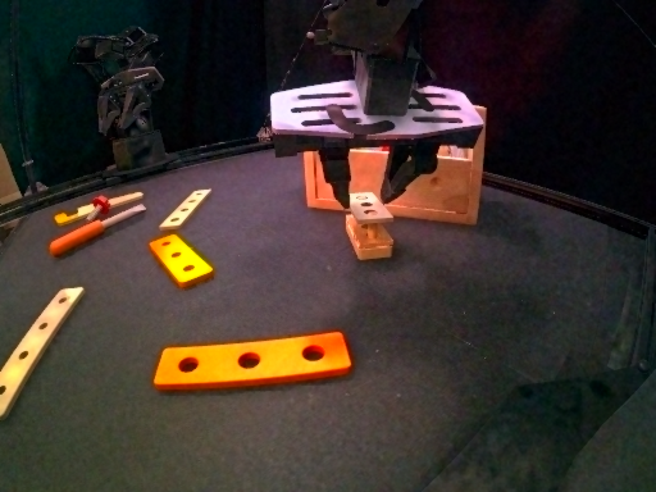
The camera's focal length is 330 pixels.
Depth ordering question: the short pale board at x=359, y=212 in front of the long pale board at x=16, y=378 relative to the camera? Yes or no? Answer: no
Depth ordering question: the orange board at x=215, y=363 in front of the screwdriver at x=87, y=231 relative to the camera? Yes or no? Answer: yes
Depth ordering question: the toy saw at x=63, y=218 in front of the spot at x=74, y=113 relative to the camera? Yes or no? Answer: yes
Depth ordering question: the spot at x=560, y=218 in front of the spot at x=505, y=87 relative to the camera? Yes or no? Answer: yes
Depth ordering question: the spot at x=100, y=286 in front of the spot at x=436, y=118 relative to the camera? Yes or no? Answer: no
